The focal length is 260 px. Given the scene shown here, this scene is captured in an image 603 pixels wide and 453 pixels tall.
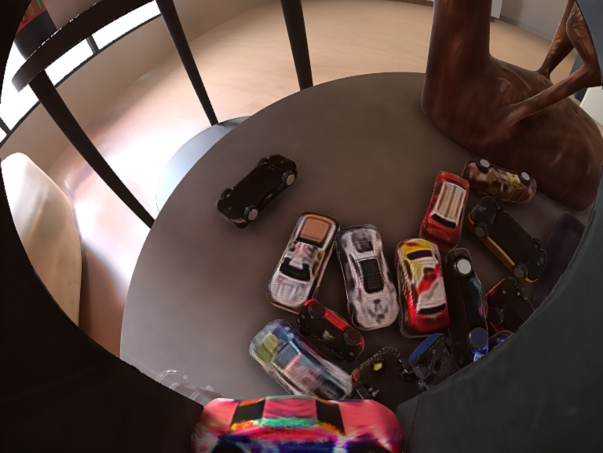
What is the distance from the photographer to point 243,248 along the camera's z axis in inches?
7.40

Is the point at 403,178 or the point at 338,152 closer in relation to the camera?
the point at 403,178

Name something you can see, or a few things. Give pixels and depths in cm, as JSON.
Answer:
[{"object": "overturned black toy car", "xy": [242, 196], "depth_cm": 19.0}, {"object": "white car", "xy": [373, 284], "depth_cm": 14.3}, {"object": "tiny red toy car", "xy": [317, 315], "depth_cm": 13.5}]

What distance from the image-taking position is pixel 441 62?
0.589 ft

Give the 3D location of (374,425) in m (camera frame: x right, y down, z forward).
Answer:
(0.022, 0.061, 0.063)

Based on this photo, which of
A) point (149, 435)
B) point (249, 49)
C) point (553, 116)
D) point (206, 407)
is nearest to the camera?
point (149, 435)

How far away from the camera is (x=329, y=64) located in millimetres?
1148

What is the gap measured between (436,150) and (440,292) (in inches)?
5.80

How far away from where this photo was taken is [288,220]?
0.643 feet

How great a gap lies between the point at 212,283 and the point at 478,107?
25.9 centimetres

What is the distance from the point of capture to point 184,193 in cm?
22.8

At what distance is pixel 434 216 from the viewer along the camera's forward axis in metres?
0.16

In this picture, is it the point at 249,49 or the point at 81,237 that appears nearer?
the point at 81,237

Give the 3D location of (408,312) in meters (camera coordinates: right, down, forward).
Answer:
(0.059, 0.048, 0.132)

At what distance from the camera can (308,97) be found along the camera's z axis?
0.29 metres

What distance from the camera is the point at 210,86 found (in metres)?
1.20

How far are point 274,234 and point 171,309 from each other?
0.310 feet

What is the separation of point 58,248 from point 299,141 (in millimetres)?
813
